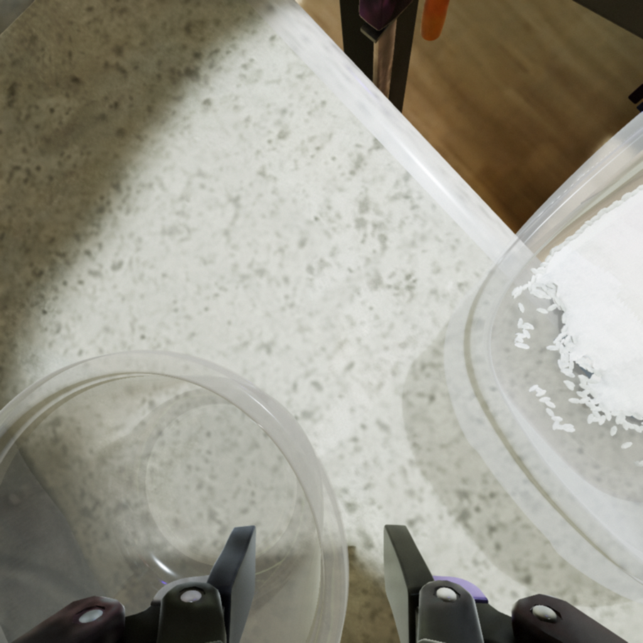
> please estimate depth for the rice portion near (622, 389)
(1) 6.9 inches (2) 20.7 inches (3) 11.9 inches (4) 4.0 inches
1
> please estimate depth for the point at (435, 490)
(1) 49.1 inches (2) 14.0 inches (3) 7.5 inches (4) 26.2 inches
3
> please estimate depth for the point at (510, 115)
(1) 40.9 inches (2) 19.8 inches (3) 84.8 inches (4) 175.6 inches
1
